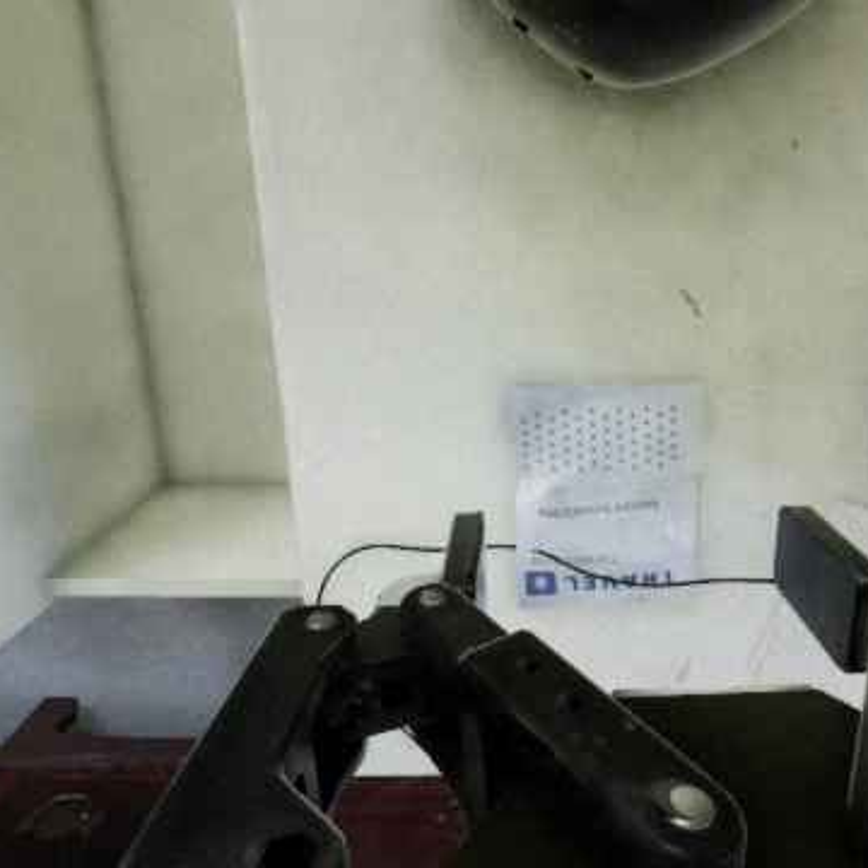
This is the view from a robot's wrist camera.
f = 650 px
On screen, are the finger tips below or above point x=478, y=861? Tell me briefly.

The finger tips appear above point x=478, y=861 in the image.

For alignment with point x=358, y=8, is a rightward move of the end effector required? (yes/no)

no

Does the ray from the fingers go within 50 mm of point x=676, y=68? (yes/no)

no

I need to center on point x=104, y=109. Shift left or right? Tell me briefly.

From what I can see, left.

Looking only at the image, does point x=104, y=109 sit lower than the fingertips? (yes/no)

No.

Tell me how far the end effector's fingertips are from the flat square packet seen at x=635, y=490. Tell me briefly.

39 mm, roughly.

